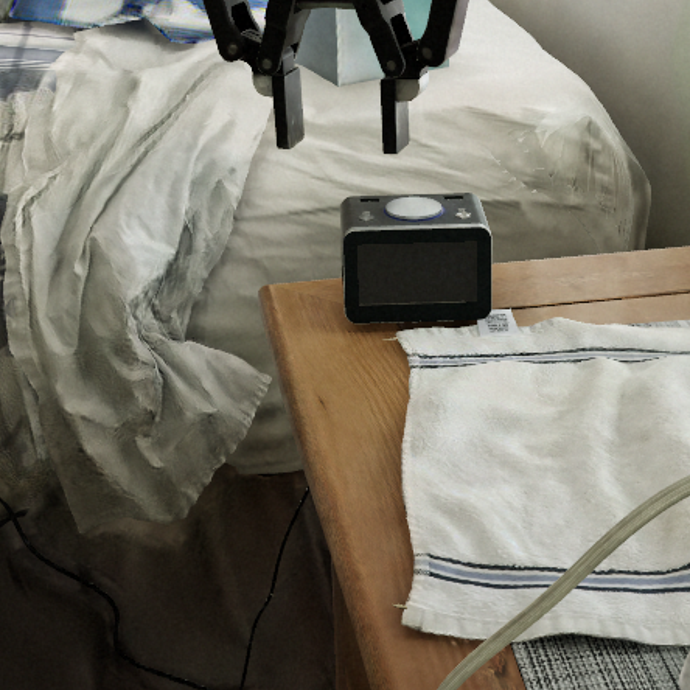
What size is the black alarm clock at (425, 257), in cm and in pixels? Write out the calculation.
Real size ≈ 9.9 cm
Edges: (342, 260), (492, 256)
Size in pixels = √((492 − 342)² + (260 − 256)²) = 150 px
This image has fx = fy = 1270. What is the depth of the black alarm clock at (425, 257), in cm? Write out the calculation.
Depth = focal length × real size / size in pixels = 1270 × 9.9 / 150 = 83.8 cm
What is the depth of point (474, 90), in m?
1.251
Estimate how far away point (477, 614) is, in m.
0.580
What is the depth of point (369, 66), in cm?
125.9
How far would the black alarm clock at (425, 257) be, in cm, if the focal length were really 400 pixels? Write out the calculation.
Depth = focal length × real size / size in pixels = 400 × 9.9 / 150 = 26.4 cm
